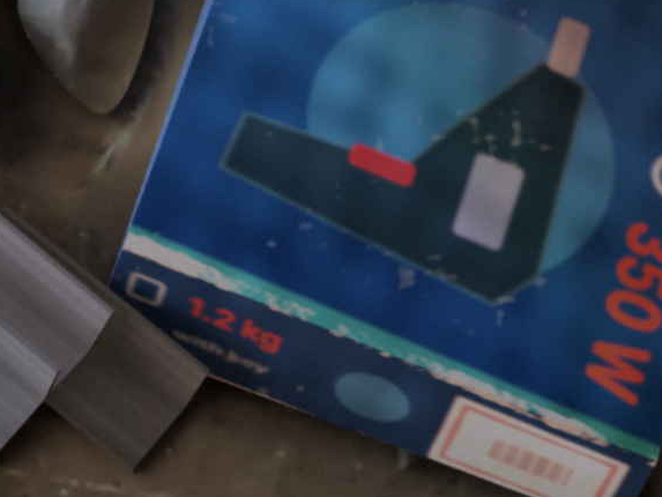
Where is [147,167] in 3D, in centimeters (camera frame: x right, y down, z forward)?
(-6.7, -3.0, 142.1)

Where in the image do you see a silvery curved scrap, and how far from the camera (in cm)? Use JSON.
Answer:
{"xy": [59, 9], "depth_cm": 143.0}

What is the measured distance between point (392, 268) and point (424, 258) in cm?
1.3

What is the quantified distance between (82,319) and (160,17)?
5.68 inches

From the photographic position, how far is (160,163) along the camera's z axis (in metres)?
1.365

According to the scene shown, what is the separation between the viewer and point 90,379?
4.502 feet

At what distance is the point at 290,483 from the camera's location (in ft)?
4.533

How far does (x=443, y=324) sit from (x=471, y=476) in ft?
0.230

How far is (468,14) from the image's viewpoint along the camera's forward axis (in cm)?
142.6

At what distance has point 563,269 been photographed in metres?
1.387

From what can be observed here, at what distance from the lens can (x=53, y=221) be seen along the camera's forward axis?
1.399m

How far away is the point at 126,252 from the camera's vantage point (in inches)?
53.07

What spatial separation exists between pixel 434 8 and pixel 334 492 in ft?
0.597

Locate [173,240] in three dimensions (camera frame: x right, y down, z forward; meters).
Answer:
(-0.054, -0.003, 1.353)

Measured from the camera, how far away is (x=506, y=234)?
54.64 inches

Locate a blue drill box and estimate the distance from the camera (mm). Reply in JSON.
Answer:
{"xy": [504, 157], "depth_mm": 1402}
